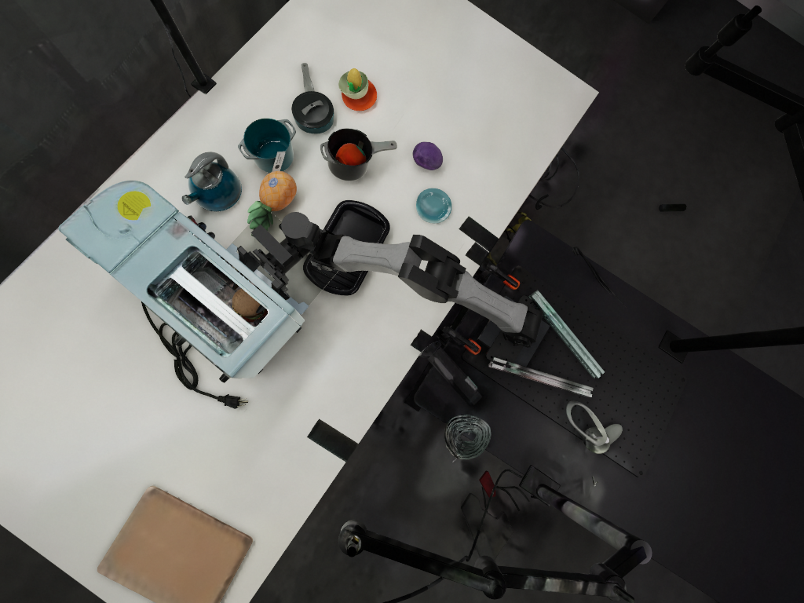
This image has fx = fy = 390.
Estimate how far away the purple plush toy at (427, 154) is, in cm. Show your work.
Actual size ≈ 8.8 cm
Opposite edges: (413, 148), (442, 162)
Apparent size = sqrt((442 - 413)^2 + (162 - 148)^2) = 32 px
Depth = focal length * actual size / apparent size = 390 * 8.8 / 32 = 107.3 cm
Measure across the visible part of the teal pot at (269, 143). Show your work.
Actual size ≈ 12.8 cm
Opposite edges: (238, 143), (291, 146)
Apparent size = sqrt((291 - 238)^2 + (146 - 143)^2) = 53 px
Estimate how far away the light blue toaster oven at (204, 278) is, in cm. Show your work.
Actual size ≈ 47.4 cm
Opposite edges: (102, 190), (282, 346)
Apparent size = sqrt((282 - 102)^2 + (346 - 190)^2) = 238 px
Depth = focal length * actual size / apparent size = 390 * 47.4 / 238 = 77.7 cm
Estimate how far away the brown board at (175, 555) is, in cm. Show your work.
Actual size ≈ 26.5 cm
Opposite edges: (122, 527), (230, 584)
Apparent size = sqrt((230 - 122)^2 + (584 - 527)^2) = 122 px
Depth = focal length * actual size / apparent size = 390 * 26.5 / 122 = 84.7 cm
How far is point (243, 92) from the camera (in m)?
1.086
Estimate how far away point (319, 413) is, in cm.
95.2
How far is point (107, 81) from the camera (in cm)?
129.3
